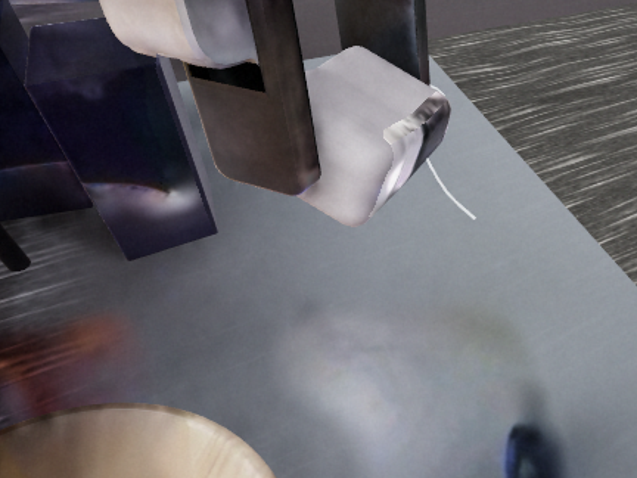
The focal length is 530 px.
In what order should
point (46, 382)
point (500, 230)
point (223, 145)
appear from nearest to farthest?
point (223, 145) < point (46, 382) < point (500, 230)

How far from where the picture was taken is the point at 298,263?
1.429 meters

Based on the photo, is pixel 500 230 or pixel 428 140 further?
pixel 500 230

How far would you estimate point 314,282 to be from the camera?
4.548 ft

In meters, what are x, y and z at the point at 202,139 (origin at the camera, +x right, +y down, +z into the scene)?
(-0.292, -0.281, 1.747)

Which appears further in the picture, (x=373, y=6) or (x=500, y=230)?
(x=500, y=230)

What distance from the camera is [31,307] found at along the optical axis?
1.401 metres

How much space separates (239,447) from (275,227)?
1.048m

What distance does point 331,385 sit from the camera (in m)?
1.202

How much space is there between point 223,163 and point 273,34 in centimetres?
3.2

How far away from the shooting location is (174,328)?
52.54 inches

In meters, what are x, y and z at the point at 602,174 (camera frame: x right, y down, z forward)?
(0.931, -0.219, 1.581)

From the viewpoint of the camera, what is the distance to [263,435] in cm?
114.7

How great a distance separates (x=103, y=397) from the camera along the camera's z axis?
1242 millimetres

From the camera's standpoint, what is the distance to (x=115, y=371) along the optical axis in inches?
50.33

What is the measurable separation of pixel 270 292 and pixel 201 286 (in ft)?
0.517

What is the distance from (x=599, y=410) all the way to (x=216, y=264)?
994mm
